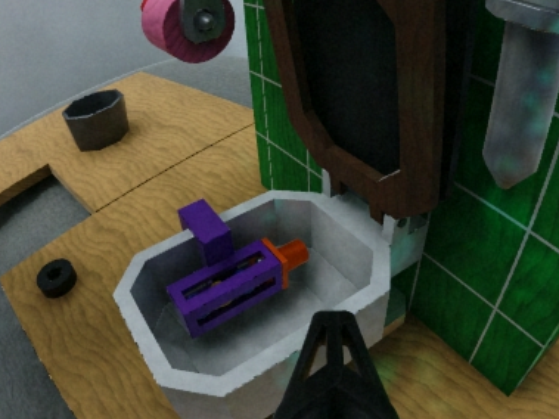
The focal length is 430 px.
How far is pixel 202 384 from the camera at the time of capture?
4.37 inches

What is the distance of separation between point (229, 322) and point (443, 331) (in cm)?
9.4

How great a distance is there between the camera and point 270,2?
0.130 metres

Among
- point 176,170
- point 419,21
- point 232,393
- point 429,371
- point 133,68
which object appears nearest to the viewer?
point 419,21

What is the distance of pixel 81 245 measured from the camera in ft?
0.815

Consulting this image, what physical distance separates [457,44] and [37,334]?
225 millimetres

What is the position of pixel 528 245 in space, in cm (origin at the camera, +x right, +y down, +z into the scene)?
(7.8, 1.0, 11.8)

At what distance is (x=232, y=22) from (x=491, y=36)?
0.106m

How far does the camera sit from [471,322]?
0.155 meters

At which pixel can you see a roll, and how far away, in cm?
(152, 25), 16.2 cm

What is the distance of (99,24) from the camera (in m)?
0.723

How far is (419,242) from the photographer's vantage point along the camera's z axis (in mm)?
161

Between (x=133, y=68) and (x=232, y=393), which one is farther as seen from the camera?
(x=133, y=68)

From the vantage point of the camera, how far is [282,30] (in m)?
0.134

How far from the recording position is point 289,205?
0.175 metres

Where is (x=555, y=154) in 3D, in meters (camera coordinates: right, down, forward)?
(0.074, -0.017, 0.099)

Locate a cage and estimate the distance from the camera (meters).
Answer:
(223,269), 0.160 meters

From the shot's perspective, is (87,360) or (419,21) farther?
(87,360)

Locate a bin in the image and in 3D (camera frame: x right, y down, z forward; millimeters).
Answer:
[105, 120], at (-144, -75, 331)

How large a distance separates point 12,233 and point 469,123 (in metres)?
0.340
